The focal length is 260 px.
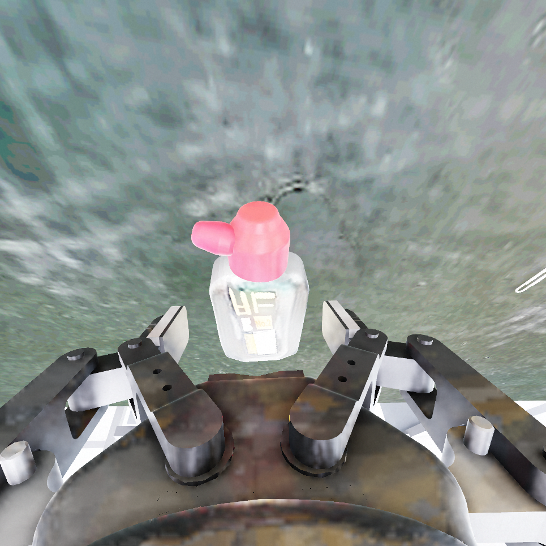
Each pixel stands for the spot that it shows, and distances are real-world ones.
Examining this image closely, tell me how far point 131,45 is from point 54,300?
15.1 cm

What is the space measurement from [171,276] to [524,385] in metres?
0.450

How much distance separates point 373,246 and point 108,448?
0.140m

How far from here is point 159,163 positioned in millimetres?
105

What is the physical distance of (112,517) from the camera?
0.045 m

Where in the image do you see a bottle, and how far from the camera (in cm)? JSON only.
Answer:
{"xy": [269, 321], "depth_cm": 13.7}

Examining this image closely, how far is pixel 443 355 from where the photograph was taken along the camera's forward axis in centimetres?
9.1

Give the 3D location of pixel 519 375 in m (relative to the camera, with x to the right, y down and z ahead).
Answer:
(0.292, 0.123, 0.311)

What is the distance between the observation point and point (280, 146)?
104mm

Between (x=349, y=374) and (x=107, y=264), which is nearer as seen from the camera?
(x=349, y=374)

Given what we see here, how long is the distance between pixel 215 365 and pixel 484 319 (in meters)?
0.231

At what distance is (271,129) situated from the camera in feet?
0.327

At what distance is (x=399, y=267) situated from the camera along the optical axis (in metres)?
0.160

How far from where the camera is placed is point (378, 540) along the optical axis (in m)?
0.023

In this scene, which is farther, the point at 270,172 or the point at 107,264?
the point at 107,264

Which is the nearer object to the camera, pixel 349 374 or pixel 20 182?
pixel 349 374

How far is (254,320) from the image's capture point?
0.445 feet

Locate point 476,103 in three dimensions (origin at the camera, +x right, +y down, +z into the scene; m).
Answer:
(0.075, -0.062, 0.099)
